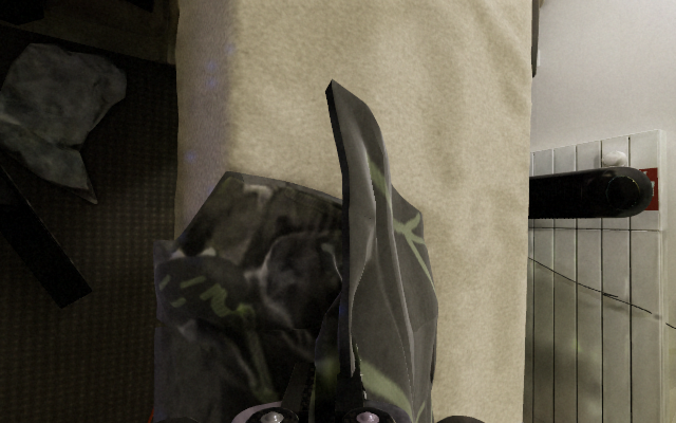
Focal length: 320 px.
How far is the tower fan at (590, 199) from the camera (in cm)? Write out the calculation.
True size: about 13.8 cm
Edge pixels: (589, 169), (591, 218)
Size in pixels = sqrt((591 - 589)^2 + (218 - 169)^2) = 49 px
Distance from the camera = focal length * true size / size in pixels = 320 * 13.8 / 49 = 90.1 cm
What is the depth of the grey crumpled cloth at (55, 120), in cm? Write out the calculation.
True size: about 39.0 cm
Edge pixels: (41, 177), (73, 52)
Size in pixels = sqrt((73 - 41)^2 + (177 - 52)^2) = 129 px
Distance from the camera = focal length * true size / size in pixels = 320 * 39.0 / 129 = 96.7 cm
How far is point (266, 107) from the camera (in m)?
0.230
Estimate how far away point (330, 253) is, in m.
0.240
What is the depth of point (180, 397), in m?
0.192
